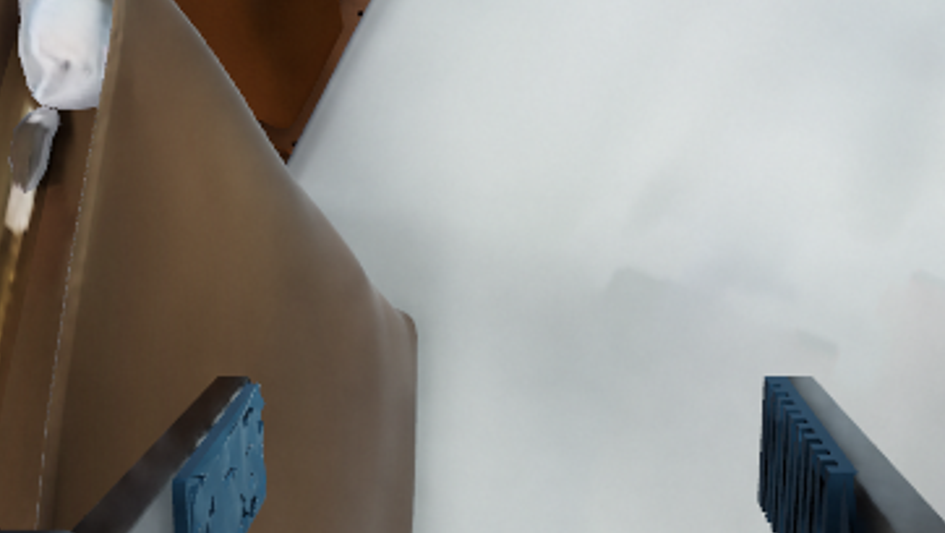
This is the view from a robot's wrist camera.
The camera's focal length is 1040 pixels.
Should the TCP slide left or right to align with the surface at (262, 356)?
left
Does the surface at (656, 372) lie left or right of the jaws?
right
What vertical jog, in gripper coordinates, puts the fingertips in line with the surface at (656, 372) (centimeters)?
down 10.1
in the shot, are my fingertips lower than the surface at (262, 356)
yes
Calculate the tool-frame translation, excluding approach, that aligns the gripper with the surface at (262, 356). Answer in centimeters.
left 7.3, down 2.0
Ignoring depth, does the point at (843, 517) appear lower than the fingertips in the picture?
yes
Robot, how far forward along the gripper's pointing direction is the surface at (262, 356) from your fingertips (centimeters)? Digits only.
10.7
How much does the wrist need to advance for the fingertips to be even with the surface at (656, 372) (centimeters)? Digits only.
33.0
